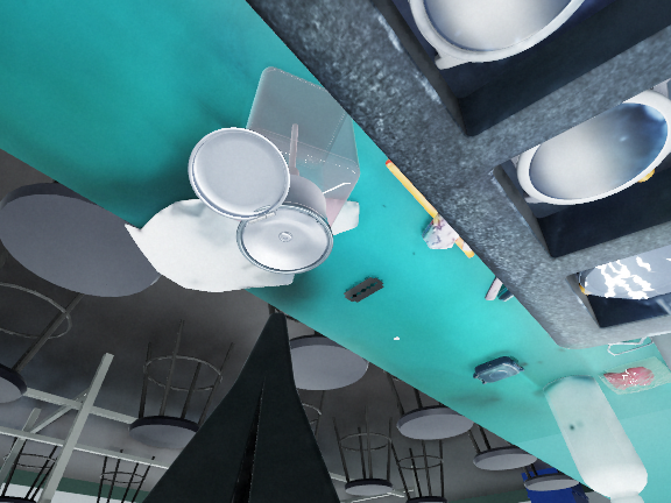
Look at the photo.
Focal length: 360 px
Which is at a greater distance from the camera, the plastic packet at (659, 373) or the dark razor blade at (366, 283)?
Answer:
The plastic packet
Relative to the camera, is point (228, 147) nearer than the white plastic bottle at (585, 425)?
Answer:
Yes
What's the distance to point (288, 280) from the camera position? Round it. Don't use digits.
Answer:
Thirty-five centimetres
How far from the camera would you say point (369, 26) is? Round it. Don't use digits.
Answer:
Ten centimetres
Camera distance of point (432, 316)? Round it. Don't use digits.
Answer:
Forty-one centimetres
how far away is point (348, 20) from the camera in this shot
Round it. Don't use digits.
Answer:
Ten centimetres
